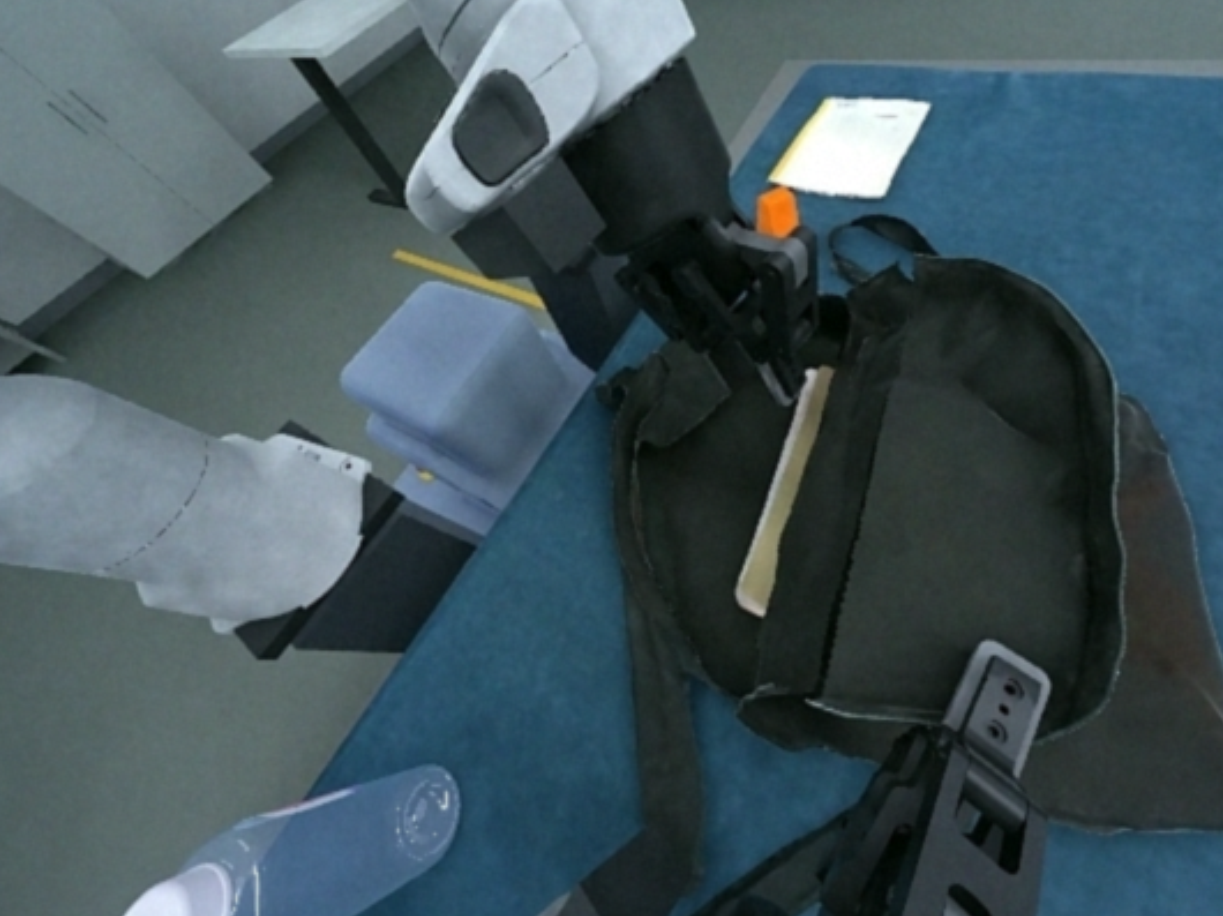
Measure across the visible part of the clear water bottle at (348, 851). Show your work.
Physical span ~ 14.1 cm
Opposite edges: (231, 904), (459, 803)
Apparent span = sqrt((459 - 231)**2 + (904 - 803)**2) = 249 px
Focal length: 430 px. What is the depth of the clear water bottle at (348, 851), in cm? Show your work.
Depth = focal length * physical span / apparent span = 430 * 14.1 / 249 = 24.3 cm
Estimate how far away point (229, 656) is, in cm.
124.1
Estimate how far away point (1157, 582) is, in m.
0.280
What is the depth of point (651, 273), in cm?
22.4
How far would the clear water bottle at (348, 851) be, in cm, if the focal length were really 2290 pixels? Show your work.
Depth = focal length * physical span / apparent span = 2290 * 14.1 / 249 = 129.7 cm
